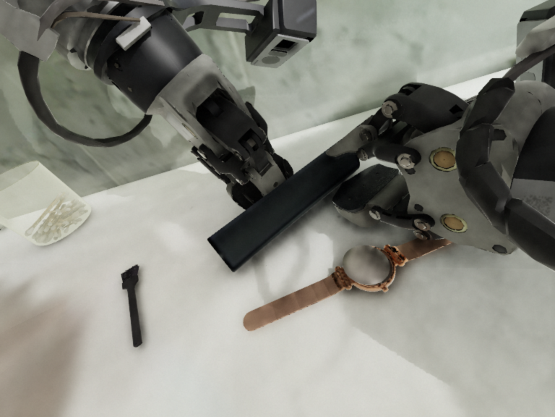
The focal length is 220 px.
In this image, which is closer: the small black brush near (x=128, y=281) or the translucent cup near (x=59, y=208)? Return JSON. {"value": "small black brush"}
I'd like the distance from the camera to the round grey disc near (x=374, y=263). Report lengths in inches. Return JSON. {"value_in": 5.9}
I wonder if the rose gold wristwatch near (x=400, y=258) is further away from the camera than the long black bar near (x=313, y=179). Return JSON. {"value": false}
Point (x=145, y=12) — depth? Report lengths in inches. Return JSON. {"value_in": 4.5}
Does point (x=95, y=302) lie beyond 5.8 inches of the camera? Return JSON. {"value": true}
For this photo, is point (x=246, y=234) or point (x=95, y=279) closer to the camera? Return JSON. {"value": "point (x=246, y=234)"}
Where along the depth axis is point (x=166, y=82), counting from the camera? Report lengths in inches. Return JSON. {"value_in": 5.1}
